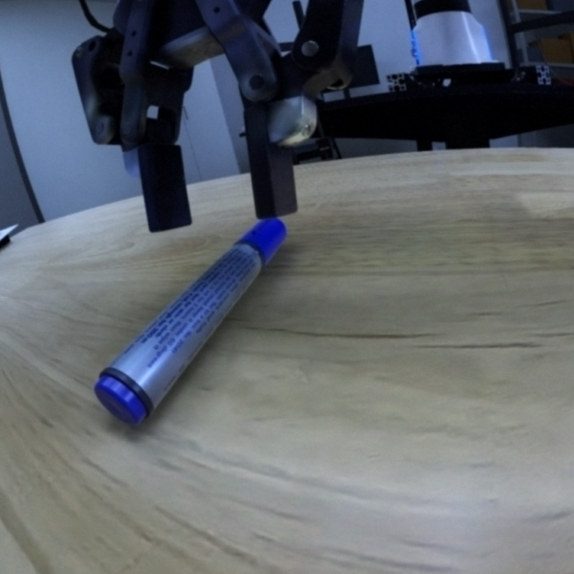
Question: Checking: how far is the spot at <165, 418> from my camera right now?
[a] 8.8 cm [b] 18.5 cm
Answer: a

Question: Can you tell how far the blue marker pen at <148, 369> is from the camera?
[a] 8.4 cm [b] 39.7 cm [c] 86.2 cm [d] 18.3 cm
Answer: a

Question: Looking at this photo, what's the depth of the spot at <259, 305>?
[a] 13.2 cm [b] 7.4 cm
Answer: a

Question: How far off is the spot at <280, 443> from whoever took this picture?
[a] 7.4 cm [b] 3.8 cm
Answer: a

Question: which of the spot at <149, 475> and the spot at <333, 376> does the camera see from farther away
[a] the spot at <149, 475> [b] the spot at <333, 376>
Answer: b

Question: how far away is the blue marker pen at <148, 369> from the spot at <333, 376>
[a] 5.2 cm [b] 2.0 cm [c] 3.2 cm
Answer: a

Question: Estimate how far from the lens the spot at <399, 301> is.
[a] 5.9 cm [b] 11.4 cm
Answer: b

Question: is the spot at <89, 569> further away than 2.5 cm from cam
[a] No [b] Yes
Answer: b

